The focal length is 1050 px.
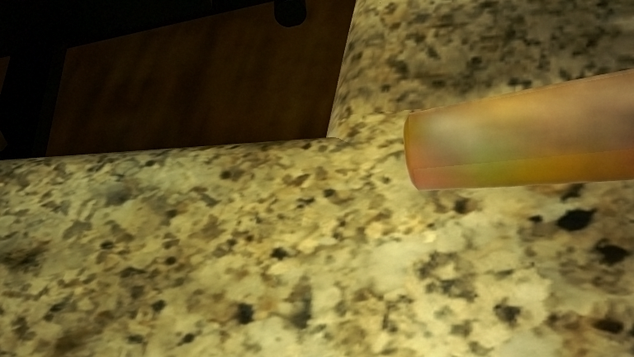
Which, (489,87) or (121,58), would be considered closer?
(489,87)

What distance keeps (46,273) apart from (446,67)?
162mm

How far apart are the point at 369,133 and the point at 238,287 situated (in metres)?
0.078

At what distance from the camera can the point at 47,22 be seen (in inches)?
51.73

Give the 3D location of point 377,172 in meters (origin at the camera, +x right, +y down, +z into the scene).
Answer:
(0.021, -0.002, 0.356)

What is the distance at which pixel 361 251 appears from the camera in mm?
331

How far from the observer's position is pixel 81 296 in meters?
0.344

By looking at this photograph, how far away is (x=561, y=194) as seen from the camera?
32.9 centimetres

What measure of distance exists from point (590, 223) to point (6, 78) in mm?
1107

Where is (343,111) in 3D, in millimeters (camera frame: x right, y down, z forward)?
(10, -25, 386)

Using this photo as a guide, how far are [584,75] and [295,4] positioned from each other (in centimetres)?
172.1

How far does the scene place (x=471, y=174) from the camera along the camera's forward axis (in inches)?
11.64

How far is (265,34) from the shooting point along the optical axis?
209.2 centimetres

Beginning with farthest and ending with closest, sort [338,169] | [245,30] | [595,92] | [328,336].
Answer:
[245,30] → [338,169] → [328,336] → [595,92]

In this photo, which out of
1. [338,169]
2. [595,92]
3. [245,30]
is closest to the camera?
[595,92]

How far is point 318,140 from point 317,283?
0.227 ft

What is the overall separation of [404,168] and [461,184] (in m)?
0.056

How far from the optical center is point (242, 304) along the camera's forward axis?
12.82 inches

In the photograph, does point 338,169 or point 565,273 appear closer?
point 565,273

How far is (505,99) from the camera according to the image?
29.6cm

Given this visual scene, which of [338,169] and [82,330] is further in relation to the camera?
[338,169]

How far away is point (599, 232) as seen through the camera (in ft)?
1.031

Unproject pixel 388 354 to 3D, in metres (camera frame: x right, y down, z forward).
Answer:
(0.020, 0.050, 0.299)
